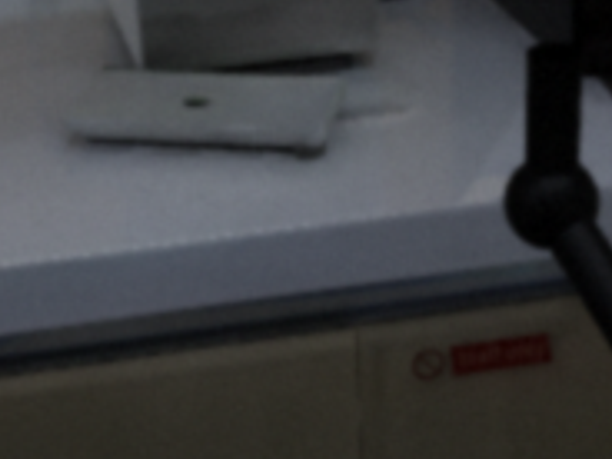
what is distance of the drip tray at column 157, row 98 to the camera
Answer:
110.8 centimetres
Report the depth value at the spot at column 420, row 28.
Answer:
128.8 centimetres
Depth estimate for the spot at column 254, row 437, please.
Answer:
105.2 centimetres
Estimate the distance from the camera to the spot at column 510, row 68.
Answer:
119.9 centimetres
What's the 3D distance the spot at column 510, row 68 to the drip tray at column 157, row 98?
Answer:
27.4 centimetres
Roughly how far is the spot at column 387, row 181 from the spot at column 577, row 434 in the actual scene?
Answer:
23.0 centimetres
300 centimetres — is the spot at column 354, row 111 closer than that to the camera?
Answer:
yep
